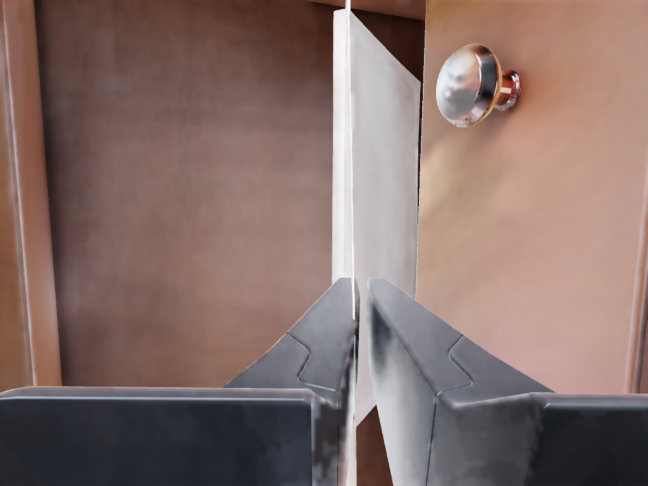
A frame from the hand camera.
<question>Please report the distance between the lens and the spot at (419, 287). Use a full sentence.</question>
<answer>The camera's distance to the spot at (419, 287) comes out to 8.5 inches.</answer>
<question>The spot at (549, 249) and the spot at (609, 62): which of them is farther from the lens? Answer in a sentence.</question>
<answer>Of the spot at (549, 249) and the spot at (609, 62), the more distant from the viewpoint is the spot at (549, 249).</answer>
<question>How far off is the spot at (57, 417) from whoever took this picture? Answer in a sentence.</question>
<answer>Looking through the camera, the spot at (57, 417) is about 1.4 inches away.</answer>
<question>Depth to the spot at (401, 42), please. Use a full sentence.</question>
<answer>The camera's distance to the spot at (401, 42) comes out to 12.1 inches.</answer>
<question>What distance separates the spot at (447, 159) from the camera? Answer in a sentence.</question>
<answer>Along the camera's viewing axis, the spot at (447, 159) is 7.7 inches out.</answer>
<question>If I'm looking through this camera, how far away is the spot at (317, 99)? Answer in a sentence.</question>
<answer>From the lens, the spot at (317, 99) is about 11.4 inches away.</answer>
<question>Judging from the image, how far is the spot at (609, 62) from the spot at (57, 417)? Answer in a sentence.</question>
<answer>The estimated distance from the spot at (57, 417) to the spot at (609, 62) is 5.9 inches.</answer>
